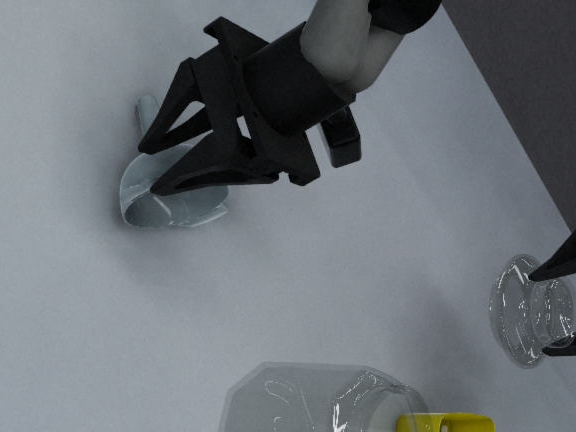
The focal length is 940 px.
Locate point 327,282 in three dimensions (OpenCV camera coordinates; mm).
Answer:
(36, 61, 862)

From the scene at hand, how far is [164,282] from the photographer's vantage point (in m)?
0.718

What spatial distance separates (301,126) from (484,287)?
0.560m

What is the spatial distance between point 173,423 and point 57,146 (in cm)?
22.4

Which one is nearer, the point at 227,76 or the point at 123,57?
the point at 227,76

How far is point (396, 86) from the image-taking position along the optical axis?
96.8cm

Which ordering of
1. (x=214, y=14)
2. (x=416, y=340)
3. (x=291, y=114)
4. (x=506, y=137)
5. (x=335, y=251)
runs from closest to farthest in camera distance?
(x=291, y=114) → (x=214, y=14) → (x=335, y=251) → (x=416, y=340) → (x=506, y=137)

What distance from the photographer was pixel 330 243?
34.21 inches

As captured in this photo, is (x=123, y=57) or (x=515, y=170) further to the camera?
(x=515, y=170)

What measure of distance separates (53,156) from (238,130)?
0.159m

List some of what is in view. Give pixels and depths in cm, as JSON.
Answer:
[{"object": "clear jar lid", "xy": [542, 307], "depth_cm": 75.4}]

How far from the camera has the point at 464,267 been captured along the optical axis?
104.1cm

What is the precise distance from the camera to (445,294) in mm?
1008

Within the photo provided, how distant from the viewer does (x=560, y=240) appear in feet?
4.022

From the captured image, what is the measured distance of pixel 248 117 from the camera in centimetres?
55.5

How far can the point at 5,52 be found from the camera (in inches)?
24.84

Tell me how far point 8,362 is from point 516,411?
67.8 cm

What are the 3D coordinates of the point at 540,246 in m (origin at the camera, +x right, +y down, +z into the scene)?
(0.319, 0.039, 1.182)
